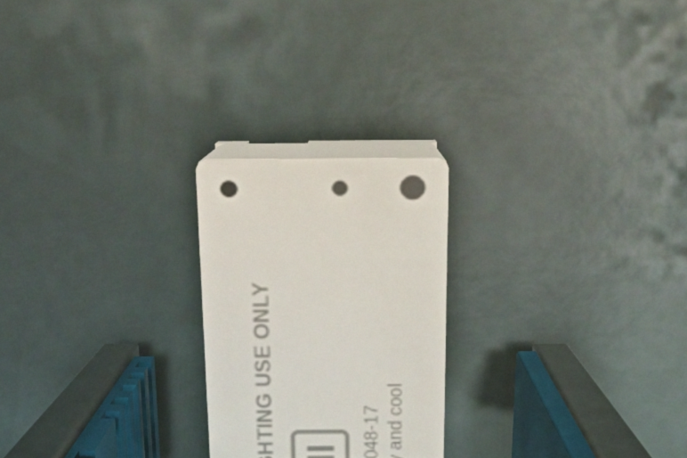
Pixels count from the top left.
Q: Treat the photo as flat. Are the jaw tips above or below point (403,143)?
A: Below.
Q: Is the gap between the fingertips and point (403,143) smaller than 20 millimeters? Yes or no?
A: No.
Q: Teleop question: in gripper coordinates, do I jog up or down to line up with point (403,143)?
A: Up.
